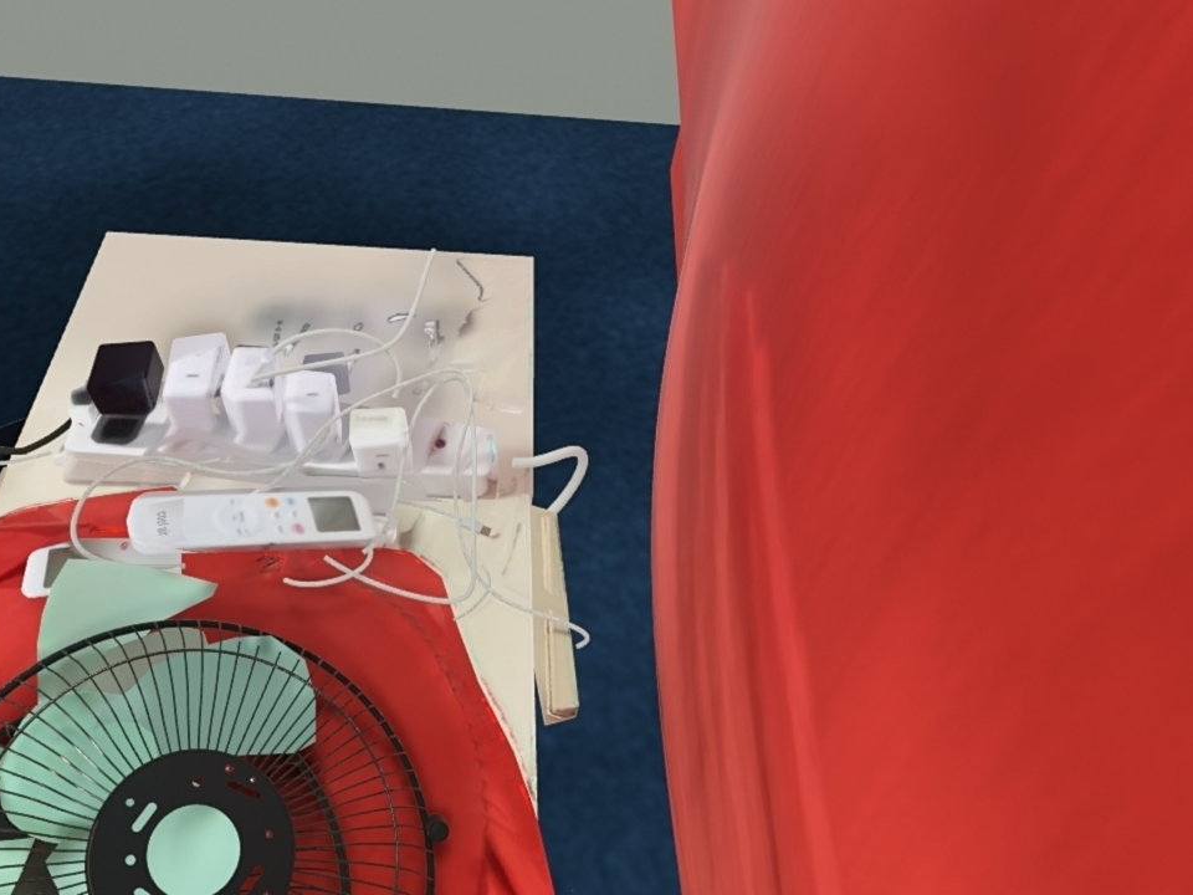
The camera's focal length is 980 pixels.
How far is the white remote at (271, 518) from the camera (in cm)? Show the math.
True size ≈ 17.4 cm
Edge pixels: (127, 522), (396, 515)
Apparent size = sqrt((396 - 127)^2 + (522 - 515)^2) = 269 px
Depth = focal length * true size / apparent size = 980 * 17.4 / 269 = 63.4 cm
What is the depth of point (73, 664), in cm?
55.0
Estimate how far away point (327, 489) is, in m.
0.659
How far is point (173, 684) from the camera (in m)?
0.521
